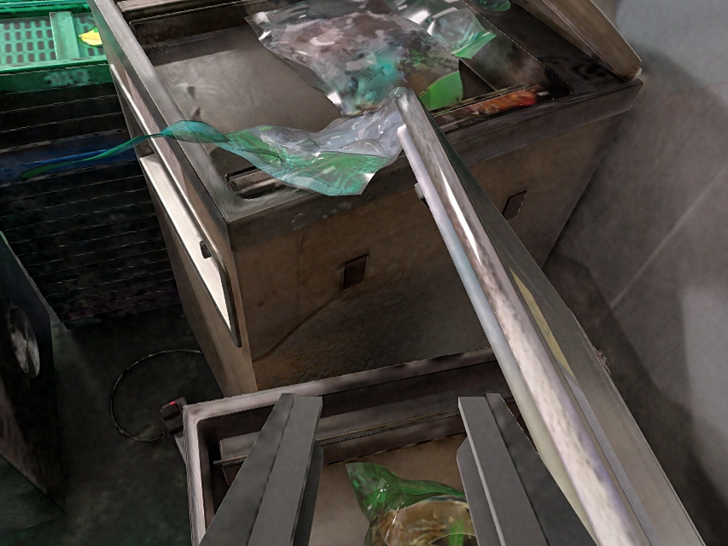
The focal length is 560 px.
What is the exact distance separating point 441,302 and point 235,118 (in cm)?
39.9

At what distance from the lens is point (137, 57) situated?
24.11 inches

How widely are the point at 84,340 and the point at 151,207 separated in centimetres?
43.5

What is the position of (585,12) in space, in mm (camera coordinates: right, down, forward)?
(214, -251, 535)

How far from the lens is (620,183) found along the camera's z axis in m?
0.787

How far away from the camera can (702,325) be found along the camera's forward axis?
661 millimetres

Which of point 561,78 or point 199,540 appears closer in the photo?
point 199,540

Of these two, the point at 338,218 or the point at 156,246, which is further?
the point at 156,246

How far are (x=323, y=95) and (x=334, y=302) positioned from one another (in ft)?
0.875

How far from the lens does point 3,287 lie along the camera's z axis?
3.363ft

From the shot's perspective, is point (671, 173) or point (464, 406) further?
point (671, 173)

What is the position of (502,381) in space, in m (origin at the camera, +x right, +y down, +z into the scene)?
(0.166, 0.131, 0.668)

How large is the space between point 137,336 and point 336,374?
0.718 m

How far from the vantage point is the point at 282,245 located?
54.2cm

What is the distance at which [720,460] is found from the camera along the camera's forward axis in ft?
2.137

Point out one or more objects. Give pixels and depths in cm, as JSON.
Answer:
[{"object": "clear bag", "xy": [319, 157], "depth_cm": 54.1}]

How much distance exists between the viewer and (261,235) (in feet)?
1.676

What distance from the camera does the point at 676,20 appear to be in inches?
26.08
